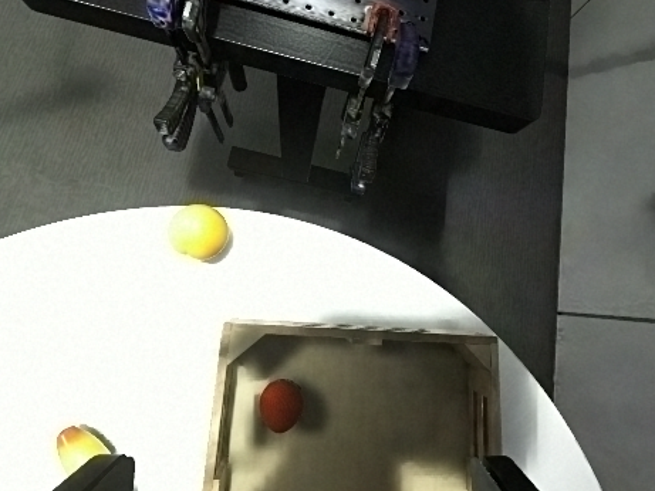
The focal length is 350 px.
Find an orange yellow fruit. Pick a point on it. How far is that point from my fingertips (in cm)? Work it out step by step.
Where the fingertips would meet: at (305, 479), depth ≈ 7.7 cm
Orange yellow fruit: at (210, 229), depth ≈ 35.7 cm
Ahead = object depth − fingertip depth = 35.7 − 7.7 = 28.0 cm
Right of the fingertips ≈ -11.8 cm
Down from the fingertips ≈ -4.5 cm
Straight-line distance = √(ahead² + right² + down²) = √(28.0² + (-11.8)² + (-4.5)²) = 30.7 cm
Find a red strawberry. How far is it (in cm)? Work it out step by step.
Pixel: (286, 412)
Edge pixels: (260, 405), (303, 405)
Size in the image = 303 − 260 = 43 px
Physical size ≈ 4.2 cm
Distance from the camera = focal length × physical size / size in the image = 350 × 4.2 / 43 = 34.2 cm
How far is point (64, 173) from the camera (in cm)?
112.2
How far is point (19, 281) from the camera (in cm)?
36.9
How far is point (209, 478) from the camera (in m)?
0.308
